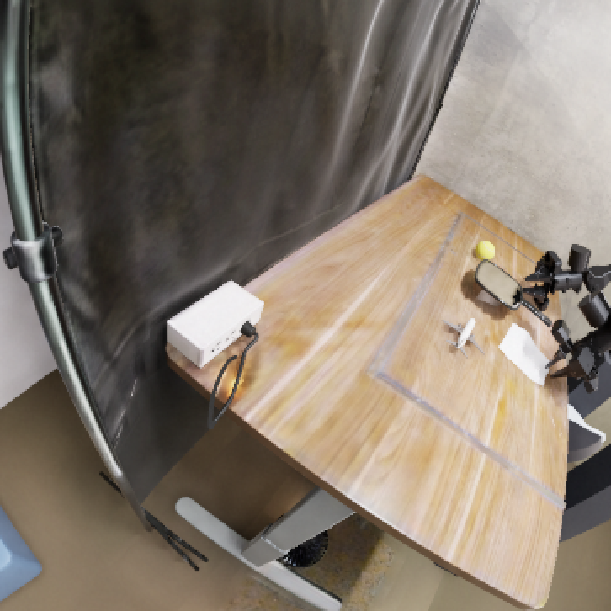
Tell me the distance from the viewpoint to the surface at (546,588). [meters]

The surface at (546,588) sits about 0.366 m away.

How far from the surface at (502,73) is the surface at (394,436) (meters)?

Approximately 1.510 m.

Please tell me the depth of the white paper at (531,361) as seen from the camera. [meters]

Maybe 0.774 m.

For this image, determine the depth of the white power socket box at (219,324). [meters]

0.509 m, roughly.

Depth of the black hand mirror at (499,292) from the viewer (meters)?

0.835 m, roughly.

